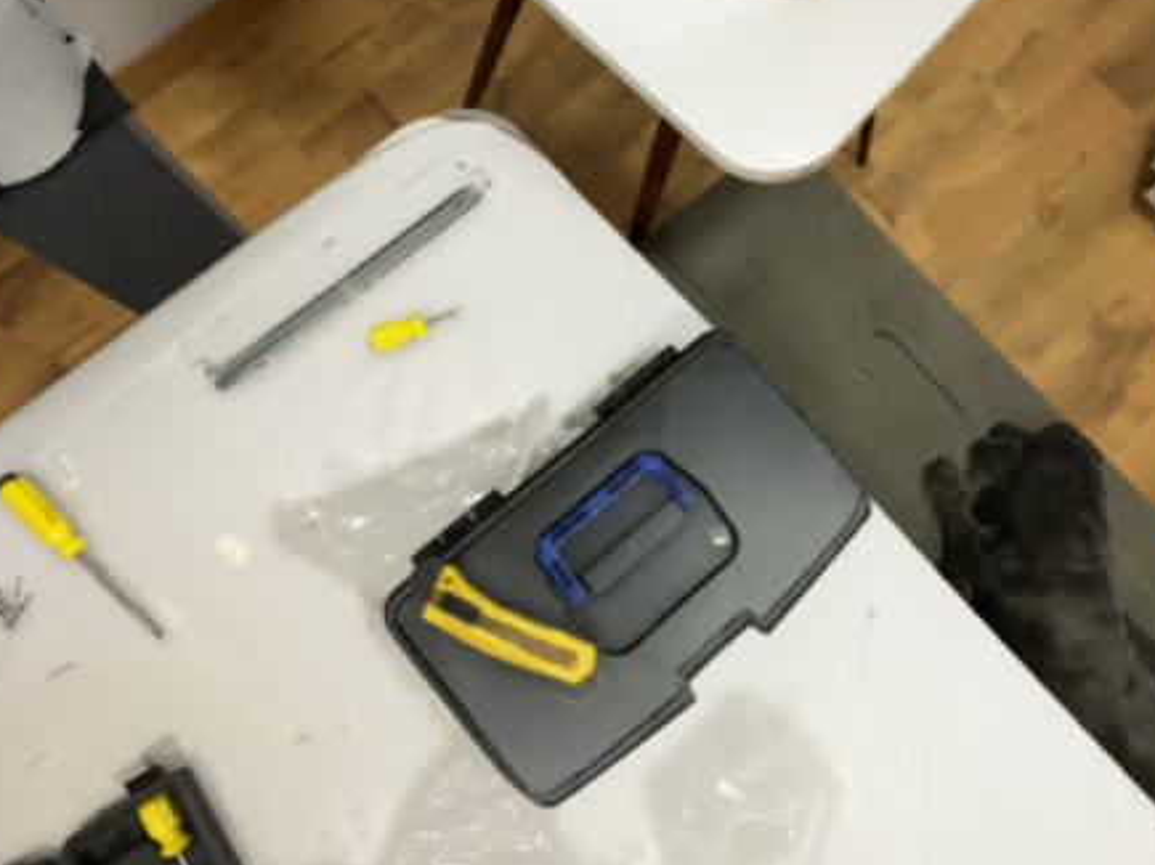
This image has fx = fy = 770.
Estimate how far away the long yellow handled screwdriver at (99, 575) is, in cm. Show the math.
Real size ≈ 20.0 cm
Edge pixels: (0, 476), (163, 639)
Size in pixels = √((163 − 0)² + (639 − 476)²) = 231 px
Depth = focal length × real size / size in pixels = 770 × 20.0 / 231 = 66.7 cm
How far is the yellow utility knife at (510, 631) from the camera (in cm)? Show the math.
Real size ≈ 14.6 cm
Edge pixels: (409, 575), (589, 676)
Size in pixels = √((589 − 409)² + (676 − 575)²) = 206 px
Depth = focal length × real size / size in pixels = 770 × 14.6 / 206 = 54.6 cm
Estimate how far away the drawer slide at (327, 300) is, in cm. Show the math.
Real size ≈ 30.8 cm
Edge pixels: (212, 382), (480, 193)
Size in pixels = √((480 − 212)² + (382 − 193)²) = 328 px
Depth = focal length × real size / size in pixels = 770 × 30.8 / 328 = 72.3 cm
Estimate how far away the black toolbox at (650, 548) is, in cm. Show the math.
Real size ≈ 34.5 cm
Edge pixels: (451, 712), (809, 419)
Size in pixels = √((809 − 451)² + (712 − 419)²) = 463 px
Depth = focal length × real size / size in pixels = 770 × 34.5 / 463 = 57.4 cm
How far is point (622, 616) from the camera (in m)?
0.58
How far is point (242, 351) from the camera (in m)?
0.71
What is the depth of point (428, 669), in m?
0.56
